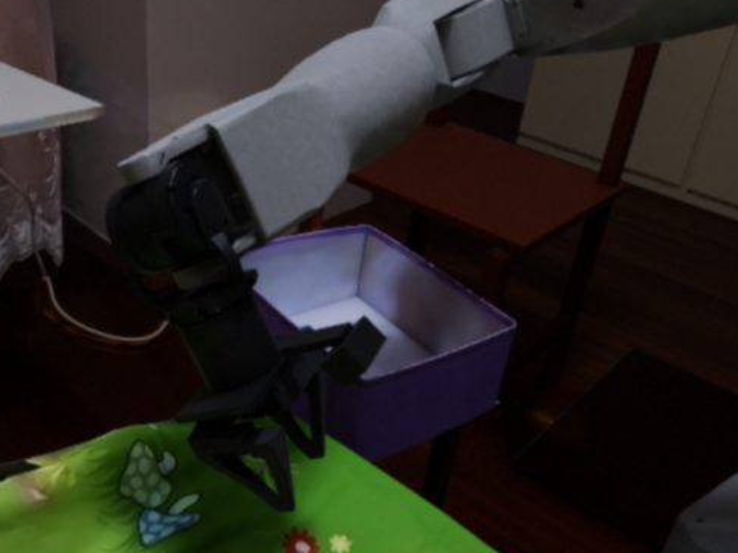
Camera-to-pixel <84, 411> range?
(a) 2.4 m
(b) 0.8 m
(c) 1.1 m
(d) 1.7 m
d
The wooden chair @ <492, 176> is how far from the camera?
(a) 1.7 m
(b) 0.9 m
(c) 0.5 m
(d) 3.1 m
a
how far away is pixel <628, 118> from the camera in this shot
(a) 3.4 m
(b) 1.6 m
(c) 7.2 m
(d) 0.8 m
b
